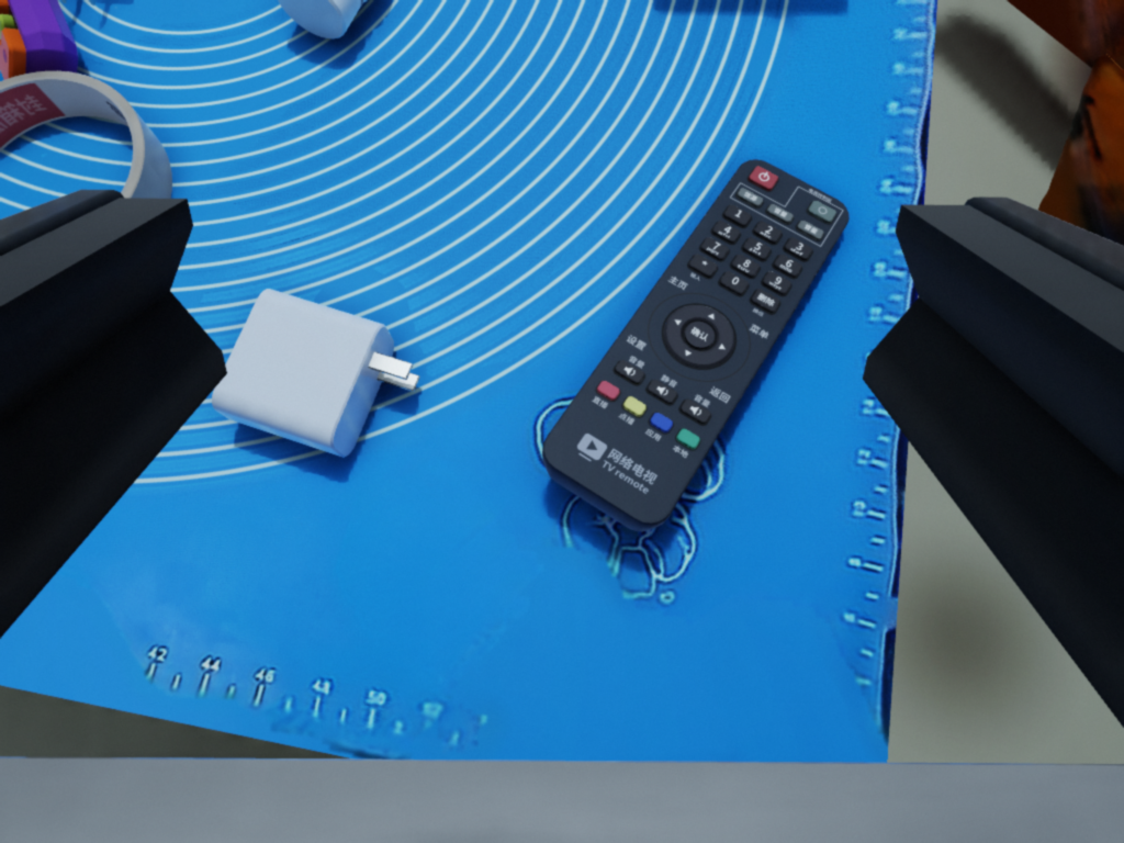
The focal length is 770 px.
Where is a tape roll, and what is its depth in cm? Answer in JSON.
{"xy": [35, 94], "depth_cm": 31.1}
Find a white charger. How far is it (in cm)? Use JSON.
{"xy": [285, 377], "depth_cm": 26.5}
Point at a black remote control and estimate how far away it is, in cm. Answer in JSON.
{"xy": [636, 444], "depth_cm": 25.5}
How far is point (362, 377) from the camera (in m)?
0.270
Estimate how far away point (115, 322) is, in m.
0.078
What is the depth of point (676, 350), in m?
0.269
